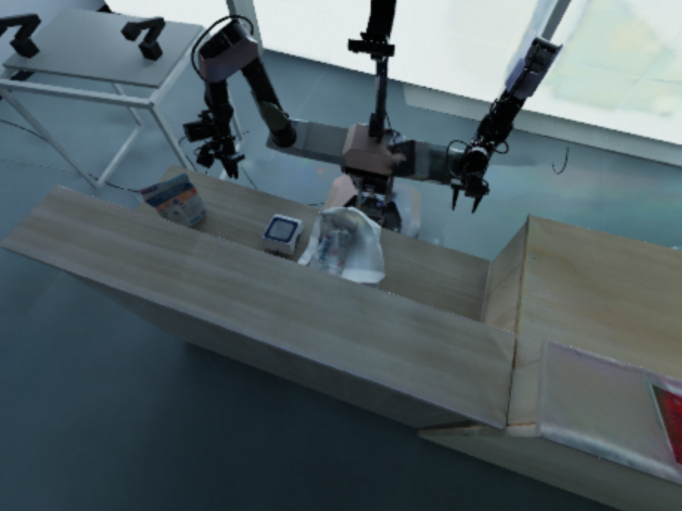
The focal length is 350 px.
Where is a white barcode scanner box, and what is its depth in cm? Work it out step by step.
Position in the image: (283, 240)
Edge pixels: (275, 250), (289, 217)
Apparent size = sqrt((289 - 275)**2 + (250 - 217)**2) = 36 px
Physical size ~ 11.7 cm
Depth = focal length * physical size / apparent size = 350 * 11.7 / 36 = 113.7 cm
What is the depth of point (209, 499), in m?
1.412
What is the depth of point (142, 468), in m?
1.458
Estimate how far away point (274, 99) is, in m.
1.059
